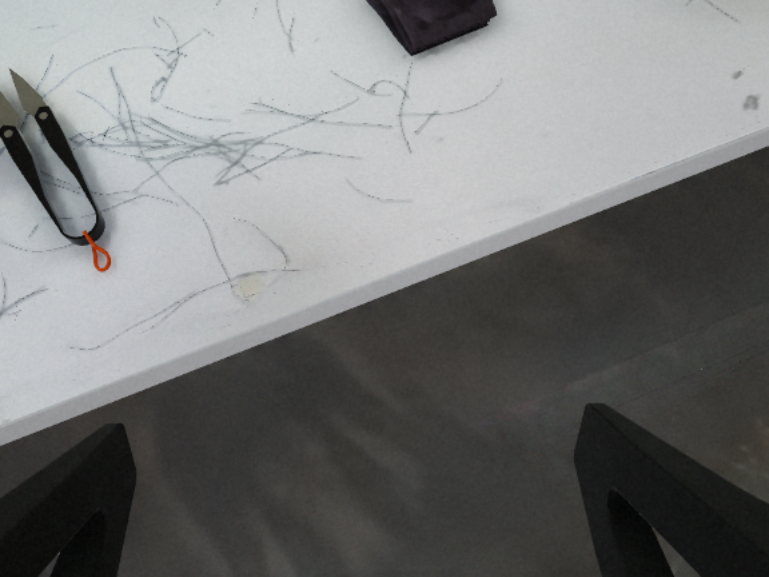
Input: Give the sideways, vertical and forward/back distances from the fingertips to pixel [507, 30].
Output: 8.1cm right, 3.1cm up and 25.7cm forward
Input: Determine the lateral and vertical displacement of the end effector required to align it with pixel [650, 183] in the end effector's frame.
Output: 14.5cm right and 3.0cm down
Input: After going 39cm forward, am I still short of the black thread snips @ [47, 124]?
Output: no
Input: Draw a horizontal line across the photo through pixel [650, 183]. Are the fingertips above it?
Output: no
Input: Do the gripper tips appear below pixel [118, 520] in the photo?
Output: no
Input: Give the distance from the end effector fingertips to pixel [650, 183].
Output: about 24.9cm
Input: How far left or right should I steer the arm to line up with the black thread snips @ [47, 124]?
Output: 14.3cm left
